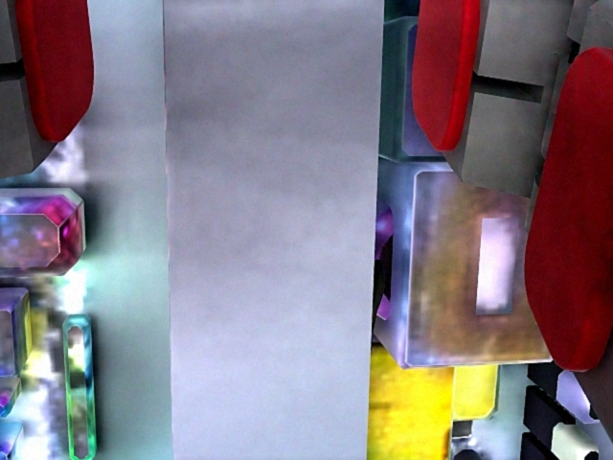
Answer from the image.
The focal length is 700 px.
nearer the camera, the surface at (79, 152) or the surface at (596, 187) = The surface at (596, 187).
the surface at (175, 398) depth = 0.167 m.
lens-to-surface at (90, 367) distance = 0.225 m.
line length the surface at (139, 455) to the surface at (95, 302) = 0.057 m.
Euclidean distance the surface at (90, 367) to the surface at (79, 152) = 0.069 m.
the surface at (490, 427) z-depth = 0.262 m.
